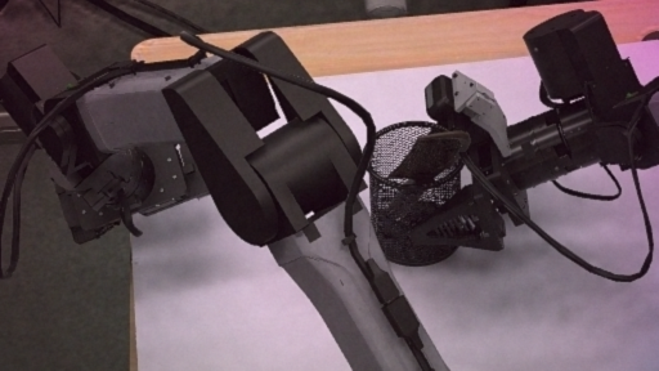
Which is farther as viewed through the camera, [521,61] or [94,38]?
[94,38]

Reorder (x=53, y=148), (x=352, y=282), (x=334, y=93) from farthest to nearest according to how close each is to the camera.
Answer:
(x=53, y=148) > (x=352, y=282) > (x=334, y=93)

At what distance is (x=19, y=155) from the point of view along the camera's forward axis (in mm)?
1424

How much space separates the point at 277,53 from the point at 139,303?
410 mm

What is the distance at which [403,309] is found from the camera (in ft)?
4.150

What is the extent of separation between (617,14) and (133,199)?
2.061ft

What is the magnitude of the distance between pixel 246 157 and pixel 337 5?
1.784 meters

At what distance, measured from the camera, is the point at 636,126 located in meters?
1.499

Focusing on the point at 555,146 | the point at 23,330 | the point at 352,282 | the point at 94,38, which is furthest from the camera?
the point at 94,38

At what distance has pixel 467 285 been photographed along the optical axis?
1.626 meters

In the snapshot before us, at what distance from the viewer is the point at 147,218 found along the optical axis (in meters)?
1.709

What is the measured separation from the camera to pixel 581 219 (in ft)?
5.520

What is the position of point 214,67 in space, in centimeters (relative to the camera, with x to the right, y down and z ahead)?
(-8.1, -8.2, 129.4)

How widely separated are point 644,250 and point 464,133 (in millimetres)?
249

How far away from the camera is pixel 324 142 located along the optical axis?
50.11 inches

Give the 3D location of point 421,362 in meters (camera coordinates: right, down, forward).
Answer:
(0.063, 0.121, 1.269)

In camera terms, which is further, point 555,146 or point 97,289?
point 97,289

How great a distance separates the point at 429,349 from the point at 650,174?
512mm

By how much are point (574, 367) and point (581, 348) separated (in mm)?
23

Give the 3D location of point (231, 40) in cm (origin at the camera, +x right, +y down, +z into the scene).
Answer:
(-10.4, -15.2, 194.6)

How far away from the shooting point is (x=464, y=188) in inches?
61.77

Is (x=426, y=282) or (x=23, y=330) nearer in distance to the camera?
(x=426, y=282)

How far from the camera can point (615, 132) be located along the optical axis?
1.500 meters
